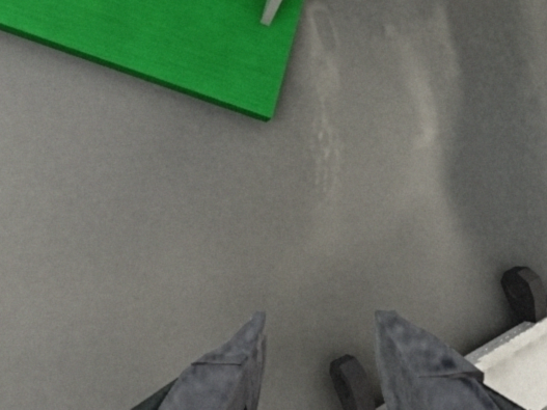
Operator: Report fingertip-to-spot at pixel (x=445, y=47) range. (Unit: centimeters) Tell me briefly.
Robot: Close to 20 cm.
Operator: Is the spot at pixel (x=433, y=141) beyond where the jaws end up after a 8 cm advance along their pointing direction? Write 1 for yes and 0 for no.
Robot: 1
Operator: how far left-right is the spot at pixel (x=433, y=141) relative to the hand
(Unit: centimeters) Tell me briefly.
Robot: Something like 6 cm right.
